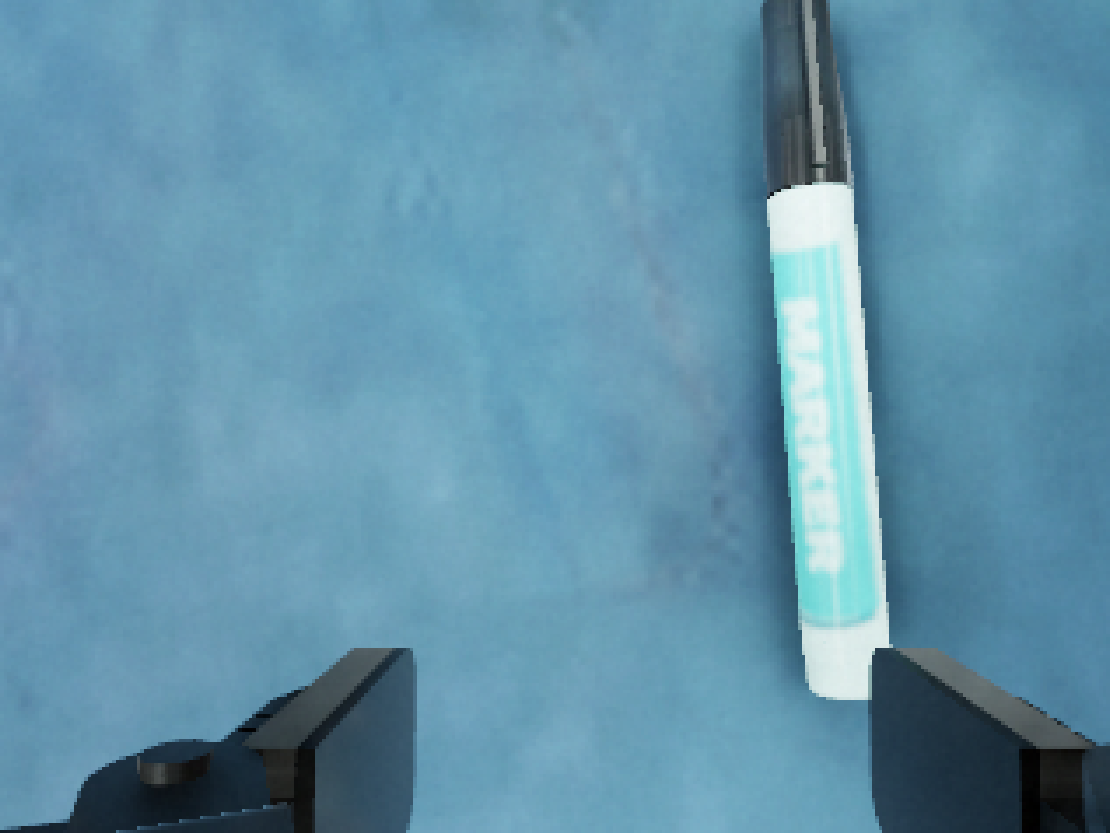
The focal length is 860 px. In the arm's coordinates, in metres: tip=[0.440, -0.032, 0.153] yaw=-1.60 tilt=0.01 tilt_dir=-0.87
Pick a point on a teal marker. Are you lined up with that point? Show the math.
Teal marker: pixel (838, 481)
Where the gripper would land: (621, 607)
Offset right in the image ≈ 0.041 m
Offset up in the image ≈ 0.028 m
Image right, in the arm's axes = (cos(yaw), sin(yaw)) = (cos(-1.60), sin(-1.60)) = (-0.029, -1.000)
Image up, in the arm's axes = (-sin(yaw), cos(yaw)) = (1.000, -0.029)
Move = offset right × image right + offset up × image up = 0.041 × (-0.029, -1.000) + 0.028 × (1.000, -0.029) = (0.027, -0.042) m
Goal = tip + move = (0.440, -0.032) + (0.027, -0.042) = (0.467, -0.074) m
Distance to move = √(0.027² + (-0.042)²) = 0.050 m
Lined up (within 0.02 m)? 0.050 ≥ 0.02, so no
